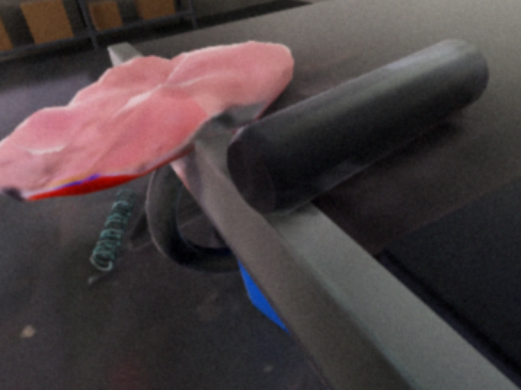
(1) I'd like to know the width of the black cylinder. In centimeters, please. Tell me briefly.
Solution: 3.4 centimeters wide.
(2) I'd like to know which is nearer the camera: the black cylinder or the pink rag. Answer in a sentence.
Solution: Pretty sure it's the black cylinder.
